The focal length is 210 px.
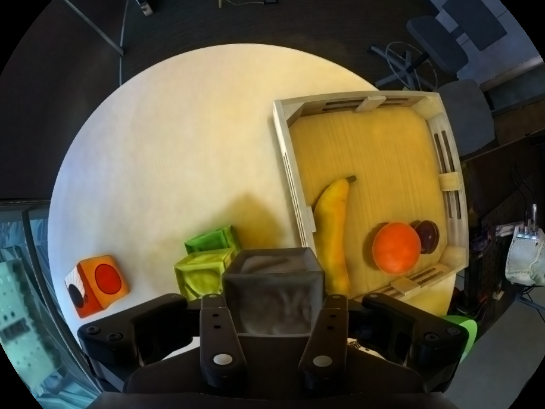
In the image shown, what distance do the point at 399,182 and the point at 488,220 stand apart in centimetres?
34.2

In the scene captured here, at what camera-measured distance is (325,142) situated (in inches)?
11.22

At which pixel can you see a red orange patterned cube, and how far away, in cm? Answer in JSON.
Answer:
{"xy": [92, 286], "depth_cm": 20.9}

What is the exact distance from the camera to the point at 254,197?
0.952 ft

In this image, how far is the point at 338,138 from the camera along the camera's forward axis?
285 mm

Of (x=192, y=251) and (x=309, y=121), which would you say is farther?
(x=309, y=121)

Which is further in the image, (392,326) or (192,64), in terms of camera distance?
(192,64)

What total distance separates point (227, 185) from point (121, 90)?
29.0 centimetres

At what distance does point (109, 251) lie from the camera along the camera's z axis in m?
0.287

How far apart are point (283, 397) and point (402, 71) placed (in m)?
1.879

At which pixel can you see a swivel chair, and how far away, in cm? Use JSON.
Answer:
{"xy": [449, 53], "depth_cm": 73.0}

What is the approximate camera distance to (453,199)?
10.35 inches

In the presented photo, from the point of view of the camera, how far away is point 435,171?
0.288 meters

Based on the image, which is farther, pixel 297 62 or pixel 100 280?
pixel 297 62

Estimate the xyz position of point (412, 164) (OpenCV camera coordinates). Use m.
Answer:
(0.227, -0.066, 0.287)

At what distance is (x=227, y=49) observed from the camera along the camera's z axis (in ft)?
0.938

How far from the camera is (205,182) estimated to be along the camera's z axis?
11.37 inches

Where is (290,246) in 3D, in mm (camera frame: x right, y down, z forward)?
(25, 59, 292)

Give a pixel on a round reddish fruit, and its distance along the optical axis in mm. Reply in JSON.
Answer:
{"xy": [402, 249], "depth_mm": 221}

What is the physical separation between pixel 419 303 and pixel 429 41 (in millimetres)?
1384
